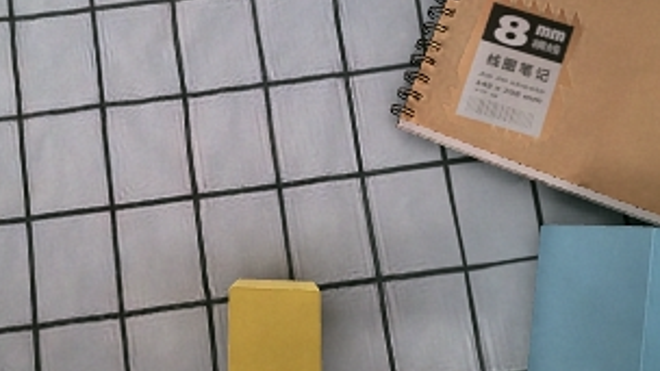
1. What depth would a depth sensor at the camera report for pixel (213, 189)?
It's 9.1in away.
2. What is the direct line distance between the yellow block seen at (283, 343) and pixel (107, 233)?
Around 3.7in, point to point.
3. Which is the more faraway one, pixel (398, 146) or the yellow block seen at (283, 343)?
pixel (398, 146)
